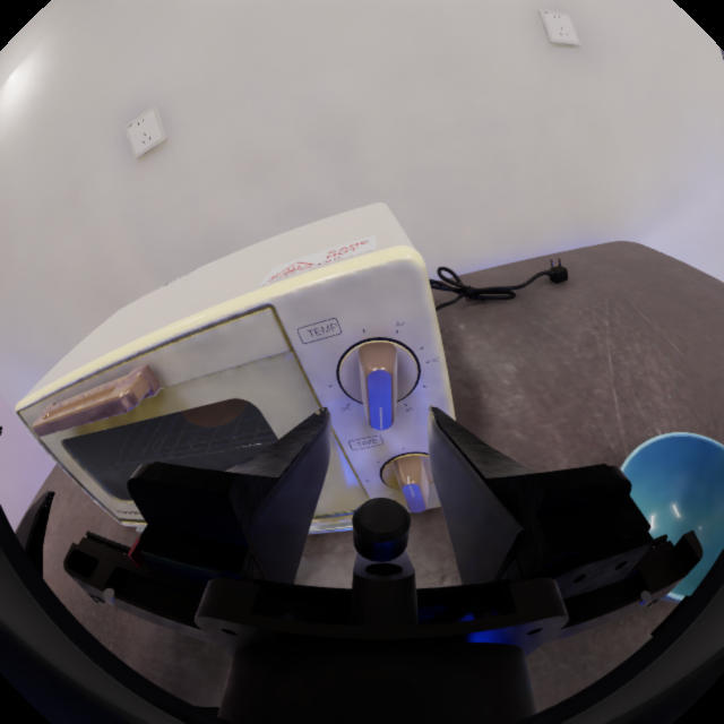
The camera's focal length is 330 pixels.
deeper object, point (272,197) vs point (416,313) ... point (272,197)
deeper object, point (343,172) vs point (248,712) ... point (343,172)
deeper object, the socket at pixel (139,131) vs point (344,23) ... socket at pixel (139,131)
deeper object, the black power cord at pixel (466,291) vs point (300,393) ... black power cord at pixel (466,291)
